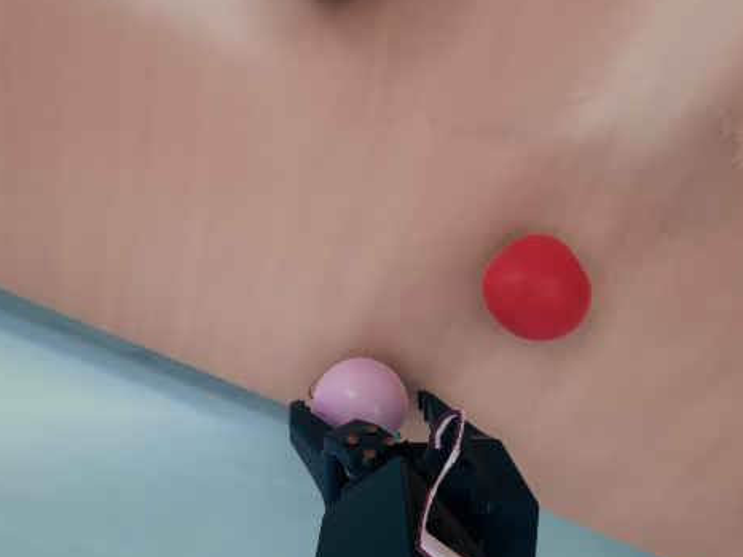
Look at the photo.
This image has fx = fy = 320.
What distance is the surface at (184, 260) from the robot's fingertips?
A: 161 millimetres
B: 79 millimetres
Answer:
A: 161 millimetres
If the gripper moves 60 millimetres in the direction it points, is it still short of the surface at (8, 248), or not?
A: Yes
B: No
Answer:
B: No
What's the planar correction from the current tool axis to the surface at (8, 248)?
A: right by 276 millimetres; down by 89 millimetres
B: left by 276 millimetres; down by 89 millimetres
C: left by 276 millimetres; up by 89 millimetres
D: right by 276 millimetres; up by 89 millimetres
Answer:
C: left by 276 millimetres; up by 89 millimetres
Going by the picture from the wrist, should the gripper shift up or shift down to point at the surface at (180, 118)?
A: up
B: down
Answer:
A: up
Along the direction of approach, how far does the surface at (180, 118) lie ahead of the tips?
Answer:
6 millimetres.
Tell me whether the surface at (180, 118) sits left of the fingers.
A: Yes
B: No
Answer:
A: Yes
